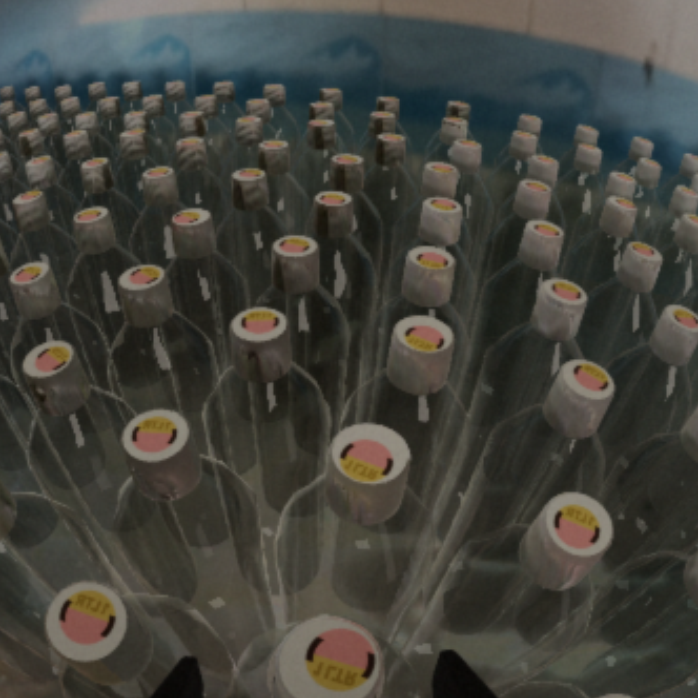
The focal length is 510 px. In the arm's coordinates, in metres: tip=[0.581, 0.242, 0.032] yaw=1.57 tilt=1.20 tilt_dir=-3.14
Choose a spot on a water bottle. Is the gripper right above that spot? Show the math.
Water bottle: pixel (316, 650)
Spot straight below the gripper: (316, 682)
Error right in the image: about 0.000 m
Error up in the image: about 0.009 m
Image right, in the arm's axes = (cos(yaw), sin(yaw)) = (cos(1.57), sin(1.57)) = (0.001, 1.000)
Image up, in the arm's axes = (-sin(yaw), cos(yaw)) = (-1.000, 0.001)
Move = error right * image right + error up * image up = 0.000 * (0.001, 1.000) + 0.009 * (-1.000, 0.001) = (-0.009, 0.000) m
Target = tip + move = (0.581, 0.242) + (-0.009, 0.000) = (0.572, 0.242) m
Length of the move = sqrt((-0.009)^2 + 0.000^2) = 0.009 m
Lined up (within 0.02 m)? 0.009 < 0.02, so yes
